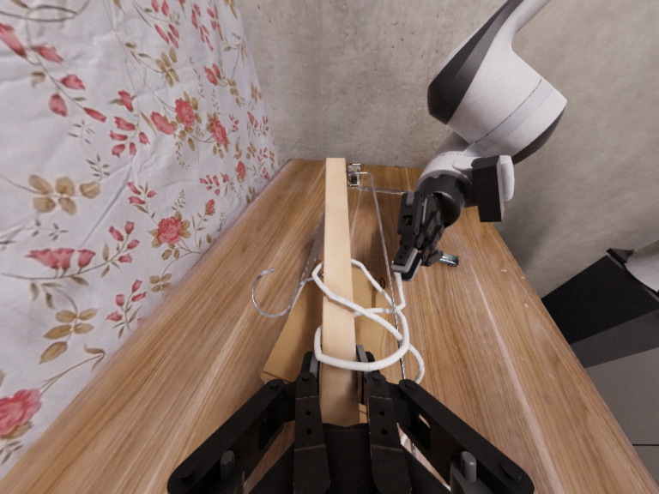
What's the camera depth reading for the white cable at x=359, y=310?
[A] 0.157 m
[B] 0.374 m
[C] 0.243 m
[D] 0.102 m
A
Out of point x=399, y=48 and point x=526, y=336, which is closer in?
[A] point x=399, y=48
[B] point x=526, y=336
B
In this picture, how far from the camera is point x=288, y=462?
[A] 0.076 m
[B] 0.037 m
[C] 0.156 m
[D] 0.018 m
A
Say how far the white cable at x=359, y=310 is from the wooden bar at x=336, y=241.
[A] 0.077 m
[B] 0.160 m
A
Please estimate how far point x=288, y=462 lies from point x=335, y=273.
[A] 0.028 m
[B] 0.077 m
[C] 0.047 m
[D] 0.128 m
D
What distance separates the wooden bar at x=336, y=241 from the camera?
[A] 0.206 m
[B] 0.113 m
A
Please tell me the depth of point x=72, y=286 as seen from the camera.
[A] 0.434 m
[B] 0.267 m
B
